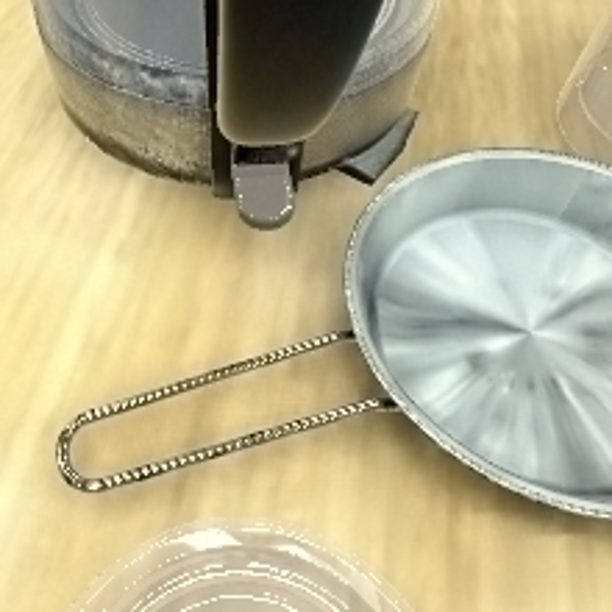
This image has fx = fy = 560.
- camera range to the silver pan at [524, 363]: 17.9 cm
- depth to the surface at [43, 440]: 14.6 cm
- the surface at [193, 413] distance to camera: 15.7 cm
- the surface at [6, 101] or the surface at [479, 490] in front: the surface at [479, 490]
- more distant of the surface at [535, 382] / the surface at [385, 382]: the surface at [535, 382]
